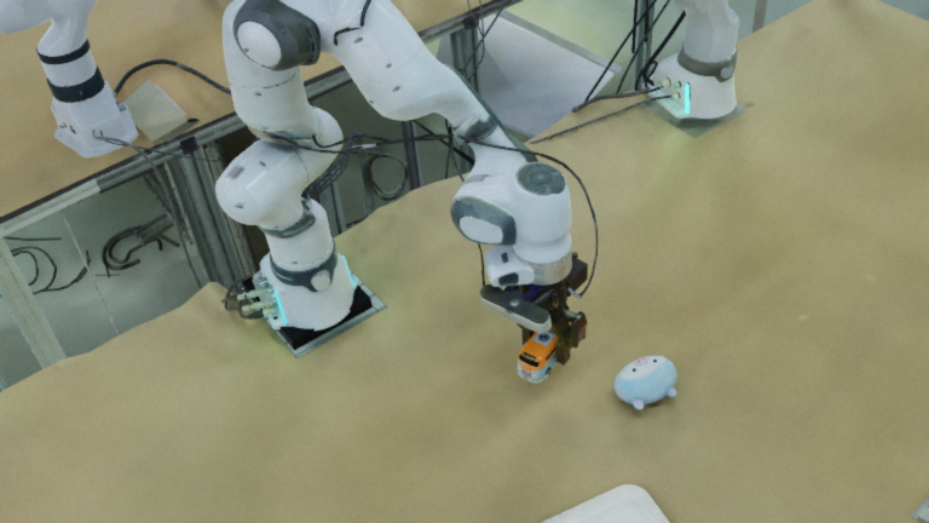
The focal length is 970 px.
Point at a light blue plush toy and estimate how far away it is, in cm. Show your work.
Pixel: (635, 391)
Edges: (615, 393), (676, 370)
Span in the image = √((676 - 615)² + (393 - 370)²) = 65 px
True span ≈ 10.8 cm
Distance from the camera = focal length · true span / span in the image = 970 · 10.8 / 65 = 161.2 cm
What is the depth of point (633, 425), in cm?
159.9
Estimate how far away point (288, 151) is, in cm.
155.5
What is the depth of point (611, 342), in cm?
173.7
